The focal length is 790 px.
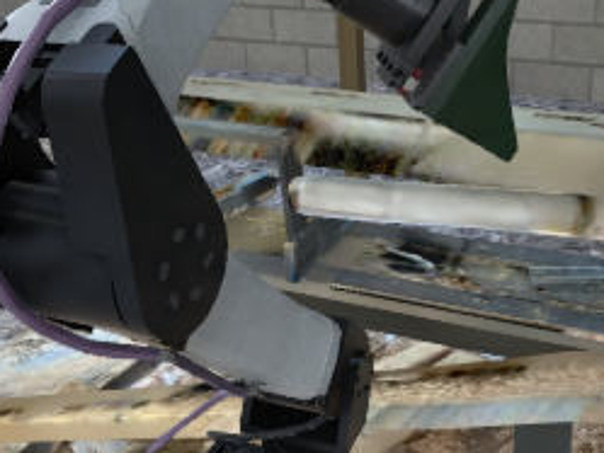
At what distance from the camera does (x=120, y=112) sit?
0.923ft

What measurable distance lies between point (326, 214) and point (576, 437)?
1.37 metres

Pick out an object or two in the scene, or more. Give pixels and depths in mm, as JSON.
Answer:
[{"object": "long scorched rod", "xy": [546, 219], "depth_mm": 551}]

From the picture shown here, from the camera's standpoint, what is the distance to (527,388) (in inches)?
31.72

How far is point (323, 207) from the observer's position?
22.54 inches

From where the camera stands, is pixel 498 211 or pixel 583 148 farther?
pixel 583 148

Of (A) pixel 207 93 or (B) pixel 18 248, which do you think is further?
(A) pixel 207 93

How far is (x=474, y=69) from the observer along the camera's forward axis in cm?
47.1

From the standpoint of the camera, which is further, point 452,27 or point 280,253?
point 280,253

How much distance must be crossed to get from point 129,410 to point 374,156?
20.76 inches

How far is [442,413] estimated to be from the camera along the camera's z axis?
2.822 ft

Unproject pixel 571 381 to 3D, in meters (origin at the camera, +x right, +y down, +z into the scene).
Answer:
(0.273, 0.158, 0.785)

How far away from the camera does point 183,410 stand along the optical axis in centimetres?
106.7

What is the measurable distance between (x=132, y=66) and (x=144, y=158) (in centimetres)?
3.4

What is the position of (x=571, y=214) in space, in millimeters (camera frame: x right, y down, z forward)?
(193, -8, 547)

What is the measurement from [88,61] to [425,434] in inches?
62.62

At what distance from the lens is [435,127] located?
80.2 cm

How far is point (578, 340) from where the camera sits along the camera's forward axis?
2.578 feet
